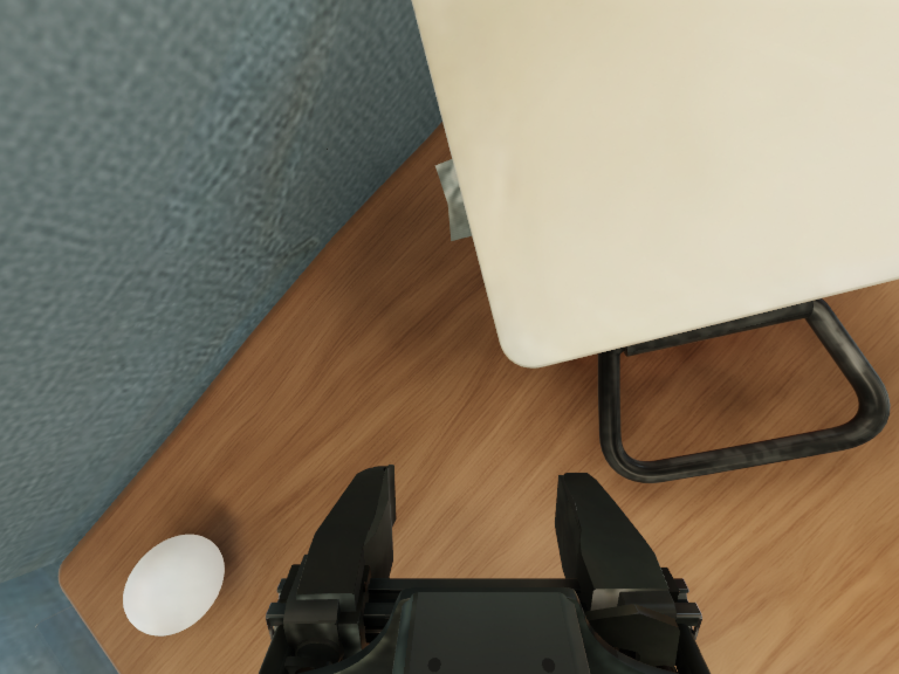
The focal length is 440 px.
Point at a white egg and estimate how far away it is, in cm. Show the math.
Location: (173, 606)
Edge pixels: (145, 555), (203, 614)
Apparent size = √((203 − 145)² + (614 − 555)²) = 83 px
True size ≈ 4.1 cm
Depth = focal length × true size ÷ apparent size = 440 × 4.1 ÷ 83 = 21.7 cm
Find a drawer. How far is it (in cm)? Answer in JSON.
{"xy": [843, 344], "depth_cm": 15.4}
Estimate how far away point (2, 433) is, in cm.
18.5
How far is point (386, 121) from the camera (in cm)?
22.8
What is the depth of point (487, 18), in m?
0.131
